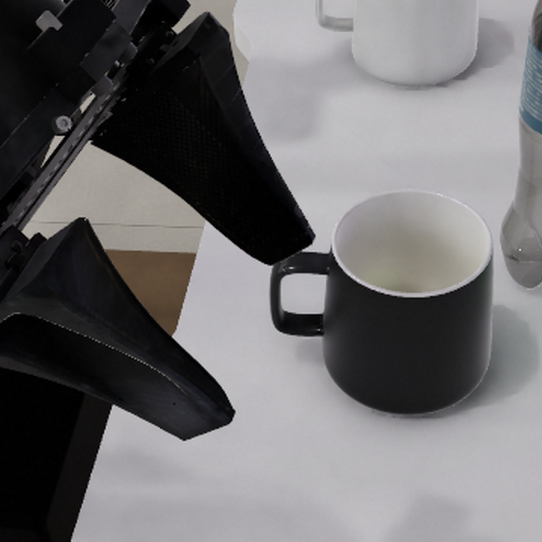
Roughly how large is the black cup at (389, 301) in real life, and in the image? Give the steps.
Actual size ≈ 11.7 cm
Opposite edges: (269, 301), (493, 301)
Size in the image = 493 − 269 = 224 px
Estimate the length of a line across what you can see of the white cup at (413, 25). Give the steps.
Actual size ≈ 11.6 cm
Opposite edges: (320, 25), (478, 25)
Size in the image = 478 − 320 = 158 px
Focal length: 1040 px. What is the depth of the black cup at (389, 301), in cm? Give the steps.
Distance = focal length × actual size ÷ size in the image = 1040 × 11.7 ÷ 224 = 54.3 cm
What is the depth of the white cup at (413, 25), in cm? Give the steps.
Distance = focal length × actual size ÷ size in the image = 1040 × 11.6 ÷ 158 = 76.4 cm
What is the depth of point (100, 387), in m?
0.281
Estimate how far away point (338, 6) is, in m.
0.867
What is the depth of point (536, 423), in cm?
55.7
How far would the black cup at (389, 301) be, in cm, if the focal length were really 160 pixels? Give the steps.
Distance = focal length × actual size ÷ size in the image = 160 × 11.7 ÷ 224 = 8.4 cm
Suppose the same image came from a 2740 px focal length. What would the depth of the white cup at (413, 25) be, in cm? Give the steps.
Distance = focal length × actual size ÷ size in the image = 2740 × 11.6 ÷ 158 = 201.2 cm
